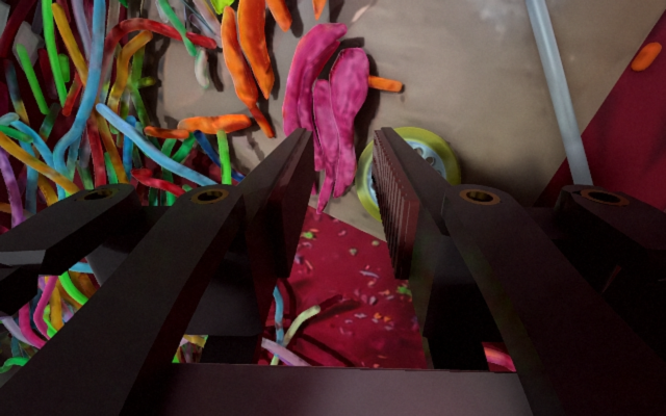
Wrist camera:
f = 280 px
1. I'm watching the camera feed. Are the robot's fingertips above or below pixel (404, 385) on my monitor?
above
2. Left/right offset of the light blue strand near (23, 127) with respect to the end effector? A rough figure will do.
left: 24cm
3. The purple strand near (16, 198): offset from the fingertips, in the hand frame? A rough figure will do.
left: 24cm / down: 5cm / forward: 6cm
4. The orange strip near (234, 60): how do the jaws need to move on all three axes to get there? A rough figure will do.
left: 7cm / up: 4cm / forward: 8cm
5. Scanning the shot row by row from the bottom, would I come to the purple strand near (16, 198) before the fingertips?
yes
